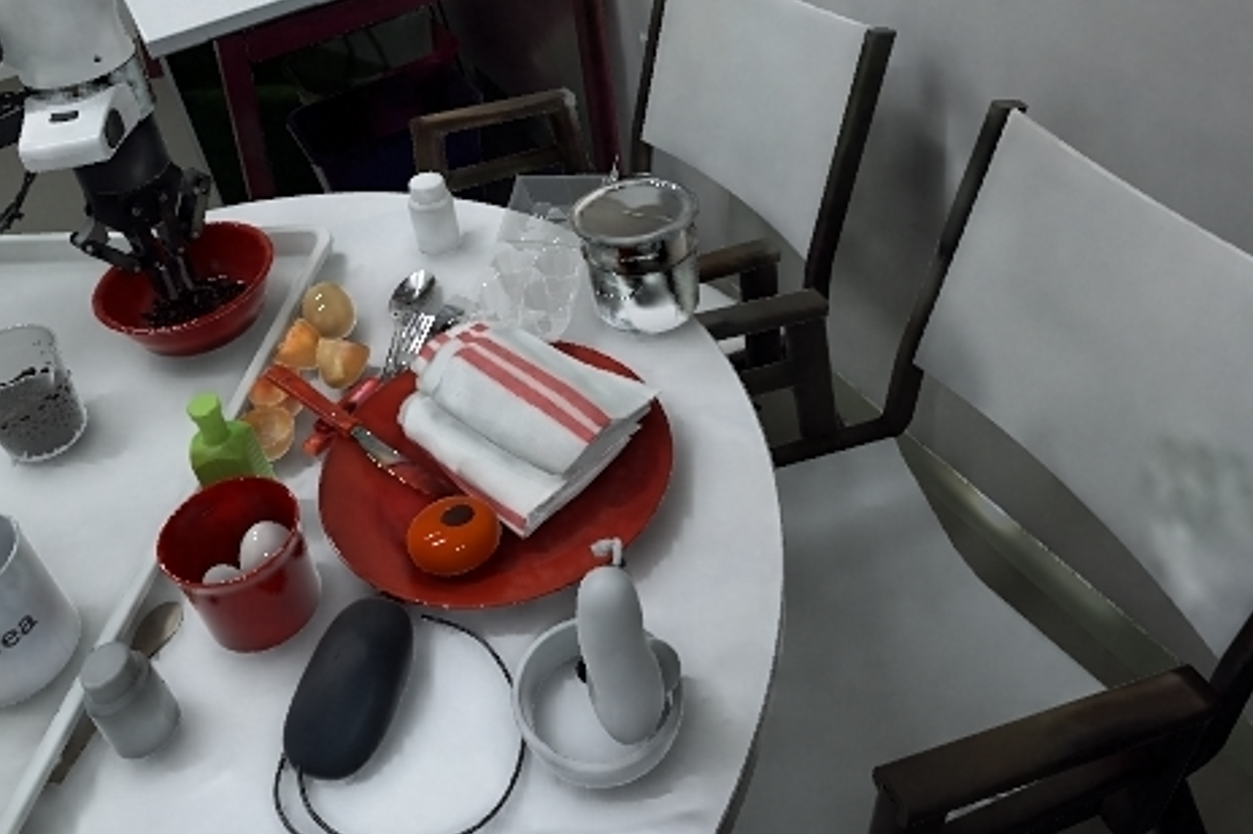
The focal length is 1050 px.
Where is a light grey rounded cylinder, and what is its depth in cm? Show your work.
Position in the image: (633, 681)
Endpoints: (513, 712), (658, 639)
Apparent size = √((658 - 513)² + (712 - 639)²) = 162 px
Physical size ≈ 9.2 cm
Depth = focal length · physical size / apparent size = 1050 · 9.2 / 162 = 59.6 cm
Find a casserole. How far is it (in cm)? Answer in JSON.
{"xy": [668, 244], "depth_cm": 82.8}
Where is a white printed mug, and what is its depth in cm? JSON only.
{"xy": [12, 649], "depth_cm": 65.3}
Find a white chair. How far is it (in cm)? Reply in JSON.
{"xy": [1138, 398], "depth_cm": 90.4}
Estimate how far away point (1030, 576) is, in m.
1.455
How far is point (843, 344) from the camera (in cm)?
167.7
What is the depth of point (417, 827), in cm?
57.7
